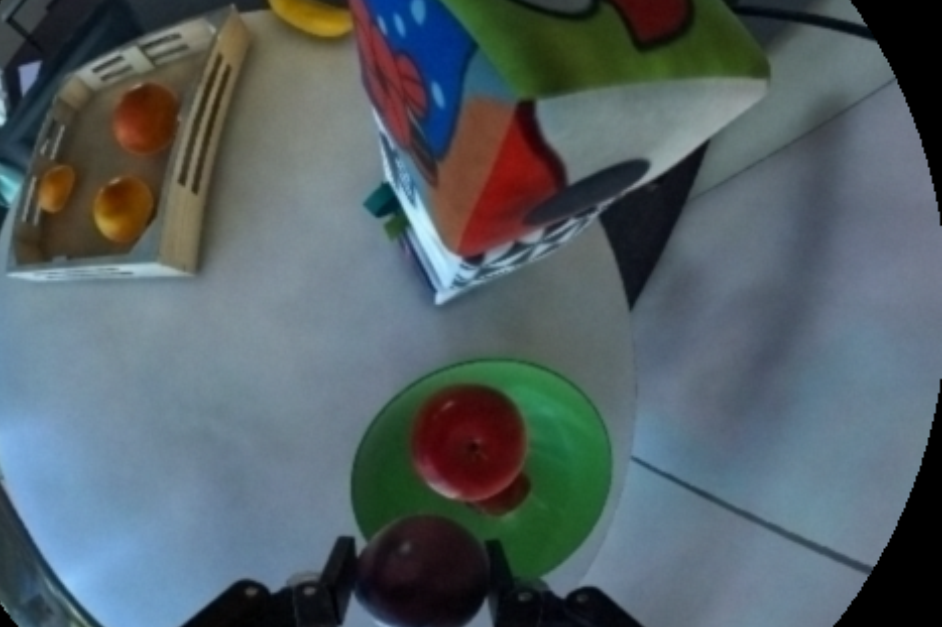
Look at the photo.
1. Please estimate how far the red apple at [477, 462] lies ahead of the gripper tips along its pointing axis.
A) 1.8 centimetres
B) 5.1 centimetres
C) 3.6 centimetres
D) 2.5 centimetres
B) 5.1 centimetres
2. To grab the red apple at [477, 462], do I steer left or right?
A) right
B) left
A) right
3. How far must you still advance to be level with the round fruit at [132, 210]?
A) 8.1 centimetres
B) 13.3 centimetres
A) 8.1 centimetres
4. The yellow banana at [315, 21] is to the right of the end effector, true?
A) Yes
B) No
B) No
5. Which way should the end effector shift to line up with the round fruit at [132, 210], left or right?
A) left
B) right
A) left
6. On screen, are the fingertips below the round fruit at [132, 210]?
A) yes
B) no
A) yes
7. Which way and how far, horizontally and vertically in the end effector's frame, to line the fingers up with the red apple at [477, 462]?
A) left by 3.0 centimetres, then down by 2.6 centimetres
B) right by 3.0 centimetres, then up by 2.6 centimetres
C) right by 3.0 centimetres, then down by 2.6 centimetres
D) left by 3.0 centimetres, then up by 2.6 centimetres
B) right by 3.0 centimetres, then up by 2.6 centimetres
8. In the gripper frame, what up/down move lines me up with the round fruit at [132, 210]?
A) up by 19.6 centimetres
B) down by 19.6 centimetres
A) up by 19.6 centimetres
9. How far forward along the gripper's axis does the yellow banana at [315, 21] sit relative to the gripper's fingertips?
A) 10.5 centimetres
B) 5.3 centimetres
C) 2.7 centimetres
A) 10.5 centimetres
